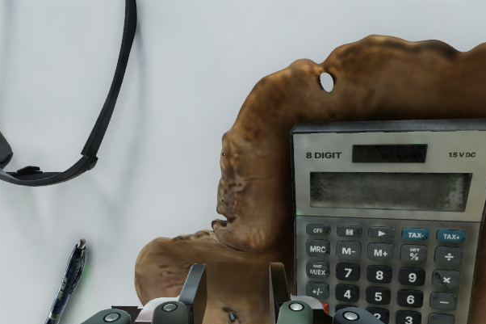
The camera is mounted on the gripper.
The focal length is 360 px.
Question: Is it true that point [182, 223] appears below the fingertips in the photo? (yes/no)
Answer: no

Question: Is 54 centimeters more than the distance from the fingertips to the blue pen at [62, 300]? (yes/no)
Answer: yes

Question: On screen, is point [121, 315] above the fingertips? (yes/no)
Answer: no

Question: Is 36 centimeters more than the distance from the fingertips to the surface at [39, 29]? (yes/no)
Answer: yes

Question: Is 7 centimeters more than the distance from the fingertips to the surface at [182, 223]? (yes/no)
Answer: no

